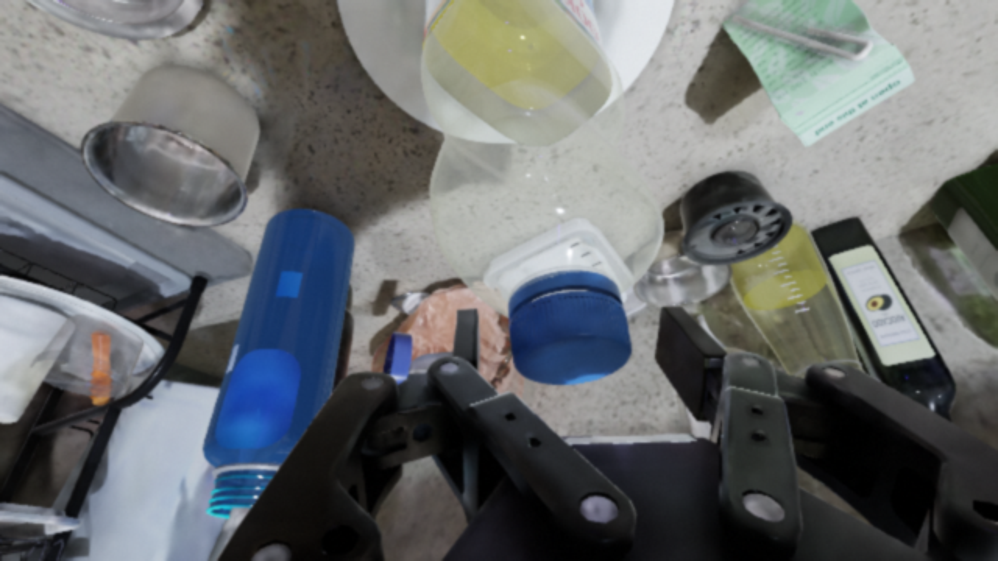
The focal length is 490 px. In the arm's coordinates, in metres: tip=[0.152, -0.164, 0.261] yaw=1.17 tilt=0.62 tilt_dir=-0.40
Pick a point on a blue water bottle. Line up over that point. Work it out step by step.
Blue water bottle: pixel (281, 340)
Where the gripper would land: (527, 44)
Offset right in the picture ≈ -0.197 m
Offset up in the picture ≈ -0.221 m
Picture right, in the arm's axes = (cos(yaw), sin(yaw)) = (cos(1.17), sin(1.17)) = (0.390, 0.921)
Picture up, in the arm's axes = (-sin(yaw), cos(yaw)) = (-0.921, 0.390)
Move = offset right · picture right + offset up · picture up = -0.197 · (0.390, 0.921) + (-0.221) · (-0.921, 0.390) = (0.127, -0.268) m
Target = tip + move = (0.152, -0.164) + (0.127, -0.268) = (0.279, -0.432) m
Length of the move = √(0.127² + (-0.268)²) = 0.297 m
Lined up to begin with (within 0.02 m)? 0.297 ≥ 0.02, so no
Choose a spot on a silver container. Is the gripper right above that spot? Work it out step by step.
Silver container: pixel (183, 142)
Where the gripper would land: (527, 44)
Offset right in the picture ≈ -0.287 m
Offset up in the picture ≈ -0.139 m
Picture right, in the arm's axes = (cos(yaw), sin(yaw)) = (cos(1.17), sin(1.17)) = (0.390, 0.921)
Picture up, in the arm's axes = (-sin(yaw), cos(yaw)) = (-0.921, 0.390)
Move = offset right · picture right + offset up · picture up = -0.287 · (0.390, 0.921) + (-0.139) · (-0.921, 0.390) = (0.016, -0.319) m
Target = tip + move = (0.152, -0.164) + (0.016, -0.319) = (0.168, -0.483) m
Length of the move = √(0.016² + (-0.319)²) = 0.319 m
Lined up (within 0.02 m)? 0.319 ≥ 0.02, so no
